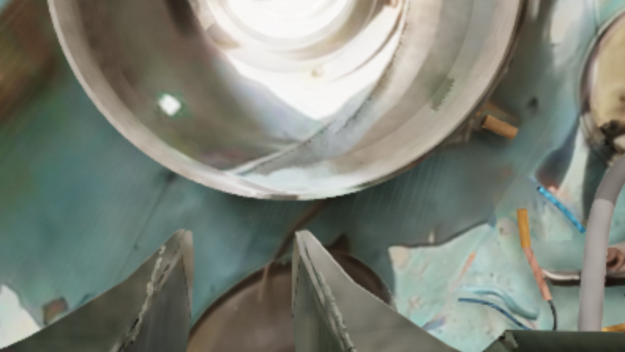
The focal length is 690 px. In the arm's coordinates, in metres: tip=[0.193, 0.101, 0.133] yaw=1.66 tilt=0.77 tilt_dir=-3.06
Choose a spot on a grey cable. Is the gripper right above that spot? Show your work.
Grey cable: at (624, 166)
Spot straight below the gripper: (245, 195)
Offset right in the picture: about 0.111 m
Offset up in the picture: about 0.008 m
Picture right, in the arm's axes = (cos(yaw), sin(yaw)) = (cos(1.66), sin(1.66)) = (-0.089, 0.996)
Picture up, in the arm's axes = (-sin(yaw), cos(yaw)) = (-0.996, -0.089)
Move = offset right * picture right + offset up * picture up = 0.111 * (-0.089, 0.996) + 0.008 * (-0.996, -0.089) = (-0.018, 0.110) m
New position = tip + move = (0.193, 0.101) + (-0.018, 0.110) = (0.175, 0.211) m
Length of the move = sqrt((-0.018)^2 + 0.110^2) = 0.111 m
Lined up (within 0.02 m)? 0.111 >= 0.02, so no
